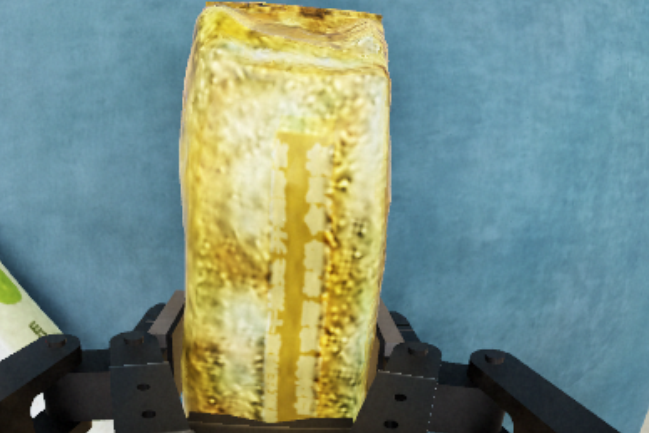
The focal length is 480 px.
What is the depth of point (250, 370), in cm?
11.5
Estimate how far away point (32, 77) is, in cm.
17.8
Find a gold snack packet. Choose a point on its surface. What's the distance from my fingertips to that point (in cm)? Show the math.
Where the fingertips would meet: pixel (277, 326), depth: about 14.9 cm
Gold snack packet: pixel (251, 96), depth: about 11.0 cm
Forward = object depth - fingertip depth = 11.0 - 14.9 = -3.9 cm
Right of the fingertips: about -0.5 cm
Down from the fingertips: about -6.6 cm
Distance = sqrt(forward^2 + right^2 + down^2) = sqrt((-3.9)^2 + (-0.5)^2 + (-6.6)^2) = 7.7 cm
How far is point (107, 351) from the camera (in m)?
0.110
